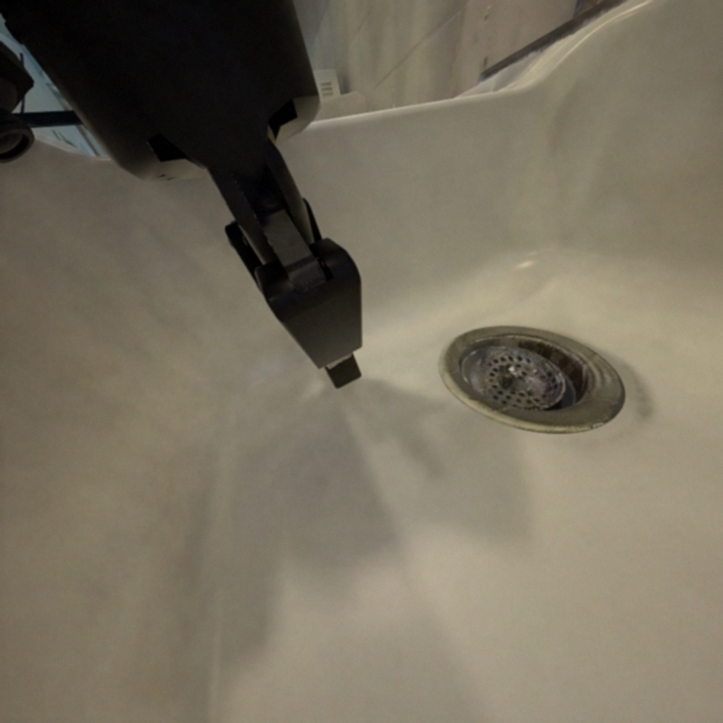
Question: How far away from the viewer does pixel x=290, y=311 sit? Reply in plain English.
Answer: Pixel x=290, y=311 sits about 2.3 inches away.

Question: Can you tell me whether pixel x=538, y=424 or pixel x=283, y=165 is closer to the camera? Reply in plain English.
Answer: That would be pixel x=283, y=165.

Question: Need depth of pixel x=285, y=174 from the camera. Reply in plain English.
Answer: It's 2.5 inches away.

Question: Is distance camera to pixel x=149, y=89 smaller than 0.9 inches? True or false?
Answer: false

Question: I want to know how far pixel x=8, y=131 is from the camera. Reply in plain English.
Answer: 3.0 inches.

